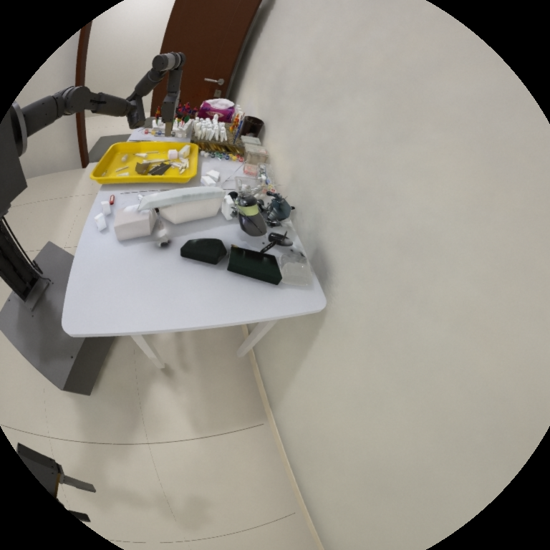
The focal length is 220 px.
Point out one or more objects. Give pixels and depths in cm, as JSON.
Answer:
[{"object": "black block", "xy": [218, 250], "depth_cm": 45.9}, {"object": "yellow plastic tray", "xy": [104, 173], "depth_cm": 50.5}, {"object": "large white foam block", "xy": [181, 203], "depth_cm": 45.6}]

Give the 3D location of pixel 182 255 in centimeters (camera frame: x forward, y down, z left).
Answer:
(44.7, -4.4, 20.3)

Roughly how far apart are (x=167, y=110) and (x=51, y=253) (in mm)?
902

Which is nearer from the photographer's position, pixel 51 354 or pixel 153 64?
pixel 153 64

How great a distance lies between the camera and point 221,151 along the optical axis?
763mm

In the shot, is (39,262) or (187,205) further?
(39,262)

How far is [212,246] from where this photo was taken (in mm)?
460

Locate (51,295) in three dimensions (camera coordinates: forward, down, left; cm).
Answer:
(58.9, 9.1, 99.0)

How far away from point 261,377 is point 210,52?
206.3 cm

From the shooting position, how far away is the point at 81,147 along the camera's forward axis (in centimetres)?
122.8

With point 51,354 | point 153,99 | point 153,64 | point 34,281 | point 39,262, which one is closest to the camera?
point 153,64

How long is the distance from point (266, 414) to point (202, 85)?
2.140 metres

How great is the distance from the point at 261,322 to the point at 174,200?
0.500m

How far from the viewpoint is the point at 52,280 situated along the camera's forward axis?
620mm

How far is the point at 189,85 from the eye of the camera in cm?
107.5

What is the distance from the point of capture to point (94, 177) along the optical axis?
1.440ft

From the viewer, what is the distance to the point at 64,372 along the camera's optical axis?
47.6cm

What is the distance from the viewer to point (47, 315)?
541 mm
